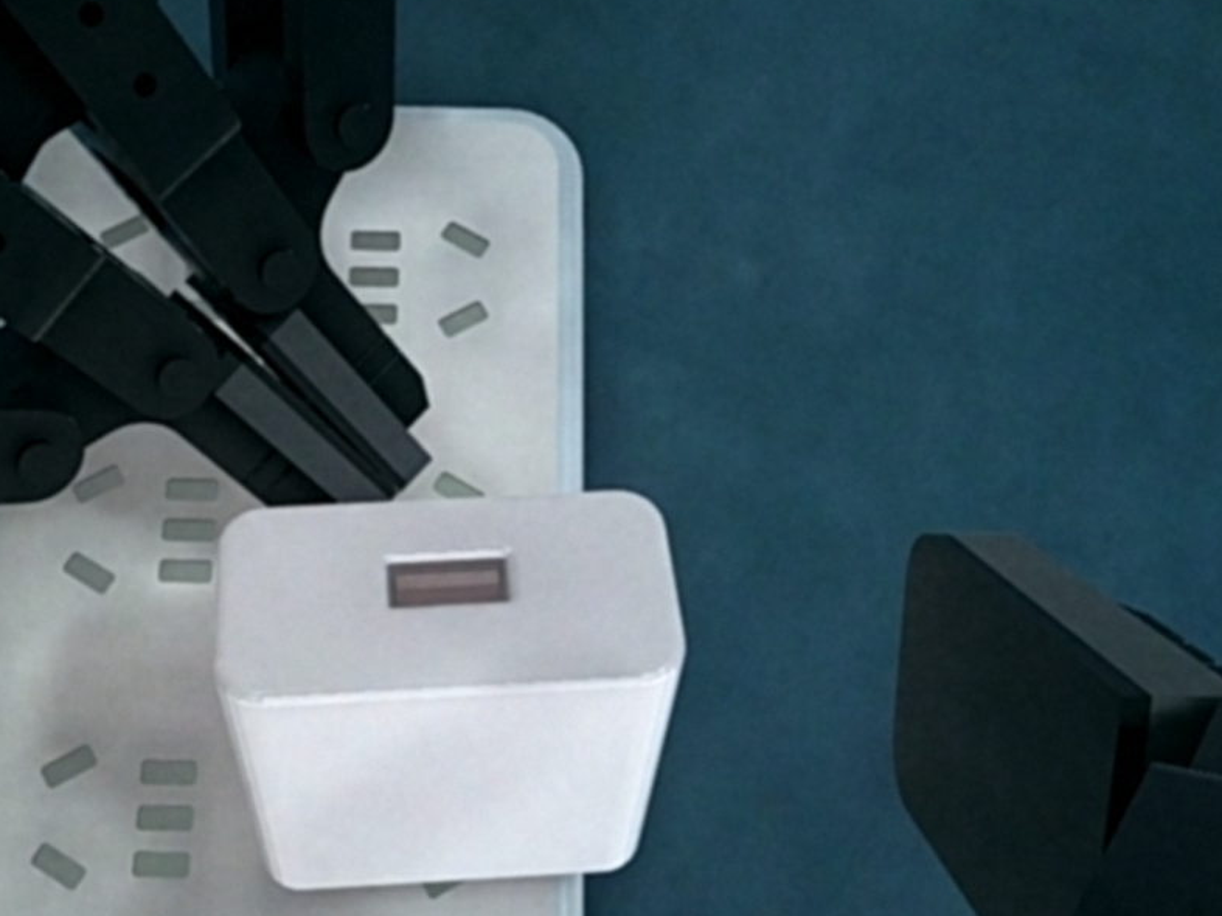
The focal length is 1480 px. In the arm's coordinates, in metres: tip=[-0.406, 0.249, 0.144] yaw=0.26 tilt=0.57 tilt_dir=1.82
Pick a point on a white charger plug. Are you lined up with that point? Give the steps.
White charger plug: pixel (545, 744)
Going straight down, the gripper lands at: (440, 754)
Error right in the picture ~ 0.012 m
Error up in the picture ~ 0.001 m
Picture right, in the arm's axes = (cos(yaw), sin(yaw)) = (cos(0.26), sin(0.26)) = (0.966, 0.257)
Picture up, in the arm's axes = (-sin(yaw), cos(yaw)) = (-0.257, 0.966)
Move = error right * picture right + error up * picture up = 0.012 * (0.966, 0.257) + 0.001 * (-0.257, 0.966) = (0.011, 0.004) m
Target = tip + move = (-0.406, 0.249) + (0.011, 0.004) = (-0.395, 0.253) m
Distance to move = sqrt(0.011**2 + 0.004**2) = 0.012 m
Lined up (within 0.02 m)? 0.012 < 0.02, so yes
